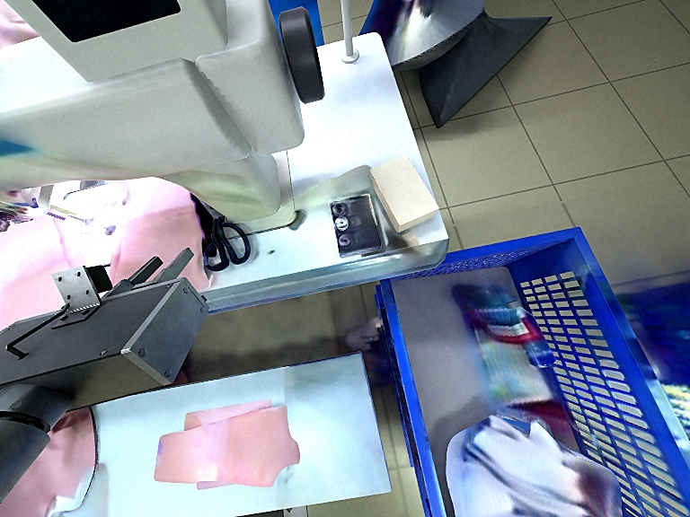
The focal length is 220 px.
<question>Determine whether the small beige box seen at (402, 207) or the blue basket seen at (530, 259) is closer to the camera.</question>
<answer>The small beige box</answer>
<question>I want to know how far the pink panel seen at (216, 446) is from the camera. Use meters.</question>
<answer>0.589 meters</answer>
<question>What is the distance between the camera and the hand wheel seen at (307, 80)? Use meters.</question>
<answer>0.228 meters</answer>
<question>How far from the small beige box seen at (402, 207) is the pink panel seen at (216, 446)? Use meters.</question>
<answer>0.753 meters</answer>
<question>What depth would a depth sensor at the camera report for the bobbin tray seen at (369, 240)? Use meters.</question>
<answer>0.362 meters</answer>
<question>Give the range difference of the point at (442, 338) relative to the point at (256, 115). Use meters.</question>
<answer>0.300 meters</answer>
